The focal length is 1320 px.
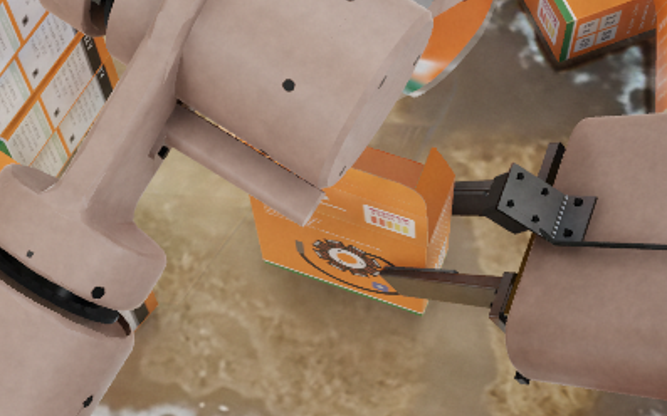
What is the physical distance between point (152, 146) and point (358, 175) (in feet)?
0.896

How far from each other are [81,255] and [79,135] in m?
0.522

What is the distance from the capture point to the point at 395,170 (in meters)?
0.745

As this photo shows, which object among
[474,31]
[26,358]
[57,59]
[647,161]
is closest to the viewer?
[26,358]

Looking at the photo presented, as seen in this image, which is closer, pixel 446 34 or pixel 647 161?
pixel 647 161

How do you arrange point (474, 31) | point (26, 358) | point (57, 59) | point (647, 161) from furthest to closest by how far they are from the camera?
point (57, 59) → point (474, 31) → point (647, 161) → point (26, 358)

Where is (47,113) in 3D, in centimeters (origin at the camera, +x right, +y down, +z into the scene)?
(-17.5, -5.8, 80.7)

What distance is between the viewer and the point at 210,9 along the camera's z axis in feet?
1.175

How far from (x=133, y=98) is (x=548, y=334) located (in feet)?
1.099

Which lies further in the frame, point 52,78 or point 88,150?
point 52,78

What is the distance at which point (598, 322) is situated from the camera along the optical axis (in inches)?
24.75

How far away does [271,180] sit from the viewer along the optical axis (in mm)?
381

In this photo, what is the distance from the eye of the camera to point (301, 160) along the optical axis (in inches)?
14.48

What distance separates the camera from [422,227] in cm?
67.8

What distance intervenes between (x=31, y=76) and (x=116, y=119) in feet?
1.397

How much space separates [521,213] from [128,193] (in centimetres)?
31.0

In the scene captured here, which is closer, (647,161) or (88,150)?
(88,150)

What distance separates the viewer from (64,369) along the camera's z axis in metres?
0.369

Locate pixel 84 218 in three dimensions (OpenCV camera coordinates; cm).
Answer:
(-6.9, 0.3, 36.6)

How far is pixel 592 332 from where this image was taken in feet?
2.063

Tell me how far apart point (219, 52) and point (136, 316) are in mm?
467

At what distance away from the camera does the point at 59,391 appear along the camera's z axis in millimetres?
371

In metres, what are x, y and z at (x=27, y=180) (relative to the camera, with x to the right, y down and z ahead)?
(-0.087, -0.008, 0.375)
